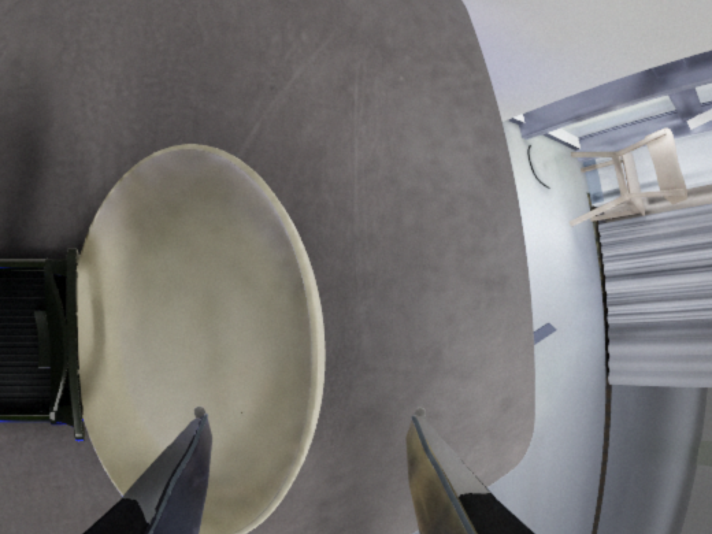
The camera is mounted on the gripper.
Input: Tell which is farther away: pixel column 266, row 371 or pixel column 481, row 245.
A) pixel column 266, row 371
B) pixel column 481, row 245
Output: B) pixel column 481, row 245
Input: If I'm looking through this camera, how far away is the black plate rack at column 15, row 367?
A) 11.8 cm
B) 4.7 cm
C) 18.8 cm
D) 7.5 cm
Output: C) 18.8 cm
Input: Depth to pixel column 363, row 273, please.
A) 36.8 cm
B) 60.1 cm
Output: A) 36.8 cm
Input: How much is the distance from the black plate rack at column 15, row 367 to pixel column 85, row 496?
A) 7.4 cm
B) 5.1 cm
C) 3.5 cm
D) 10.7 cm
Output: D) 10.7 cm
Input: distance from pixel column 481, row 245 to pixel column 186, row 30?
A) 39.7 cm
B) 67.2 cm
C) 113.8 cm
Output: A) 39.7 cm
